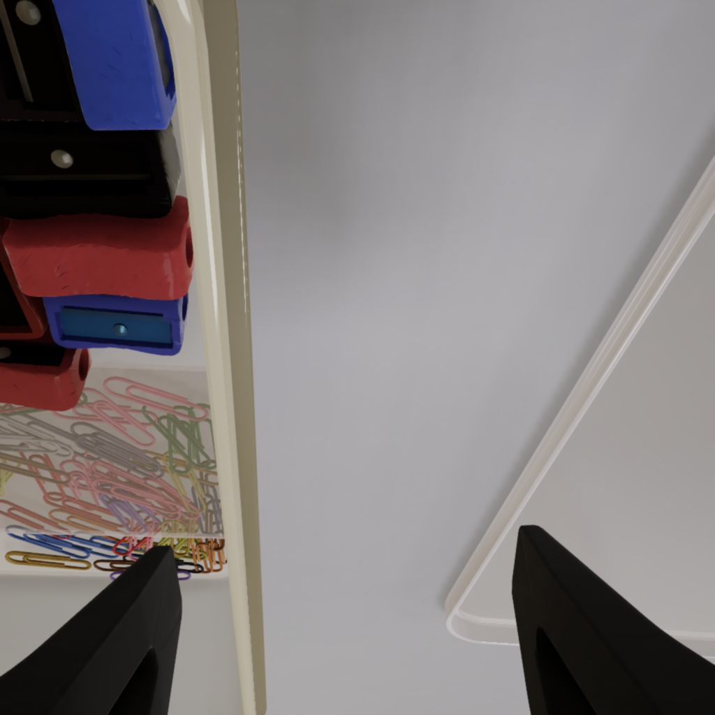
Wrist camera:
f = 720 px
Question: depth of the spot at pixel (353, 350)
Answer in cm. Digits only.
Answer: 18.3

Question: Check whether the spot at pixel (303, 431) lies at a greater depth than the spot at pixel (465, 706).
Answer: no

Question: Relative to the camera, is the spot at pixel (395, 97) farther off than the spot at pixel (334, 480)?
Answer: no

Question: Estimate the distance that separates the spot at pixel (621, 212) and the spot at pixel (465, 706). Answer in cm. Digits only.
Answer: 30.6

